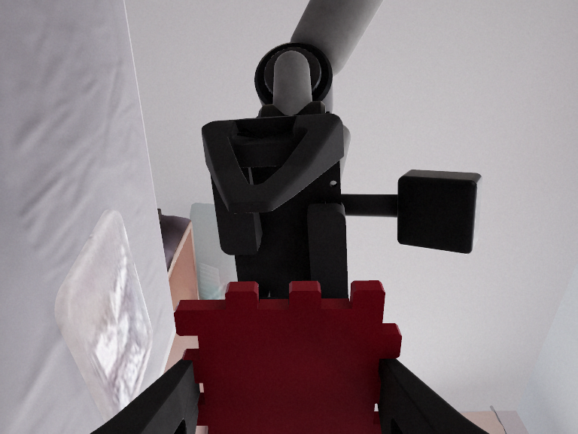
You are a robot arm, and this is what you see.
Measured in 3D, the distance from the point at (111, 420) to the point at (312, 307) is 4.5 cm.
Measured in 3D, the distance from the point at (298, 166) to the point at (205, 373) is 8.7 cm.
The distance between the lens and the point at (205, 373) is 10.3 cm.
Measured from the camera, the point at (111, 420) is 7.3 cm away.
The camera sees the point at (320, 32) at a depth of 34.5 cm.
The range from the camera to the point at (298, 166) is 16.4 cm.
As far as I can tell, the point at (370, 13) is 36.4 cm from the camera.
As far as I can tell, the point at (406, 383) is 8.7 cm from the camera.
